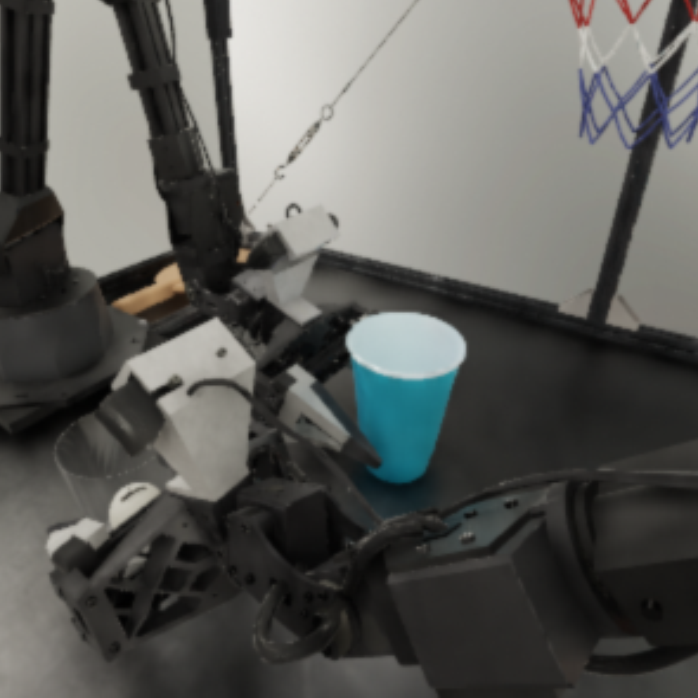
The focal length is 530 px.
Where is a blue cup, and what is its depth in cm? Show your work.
Location: (396, 422)
Edges: (405, 312), (405, 482)
Apparent span = 482 − 312 = 170 px
Actual span ≈ 13.6 cm
Distance = focal length × actual span ÷ apparent span = 530 × 13.6 ÷ 170 = 42.4 cm
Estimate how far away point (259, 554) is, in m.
0.23
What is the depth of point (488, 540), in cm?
14.7
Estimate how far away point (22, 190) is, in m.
0.48
